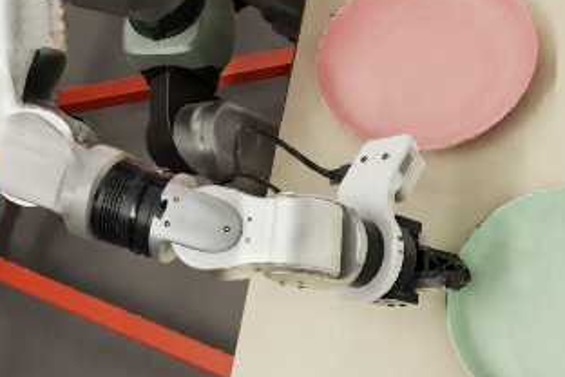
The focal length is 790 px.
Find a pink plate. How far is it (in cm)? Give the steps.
Pixel: (421, 53)
Edge pixels: (315, 58), (537, 58)
Size in the image = 537 - 315 = 222 px
True size ≈ 19.5 cm
Depth = focal length × true size / size in the image = 790 × 19.5 / 222 = 69.4 cm
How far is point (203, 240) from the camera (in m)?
0.495
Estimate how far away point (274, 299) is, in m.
0.682
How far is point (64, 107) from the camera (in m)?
1.705
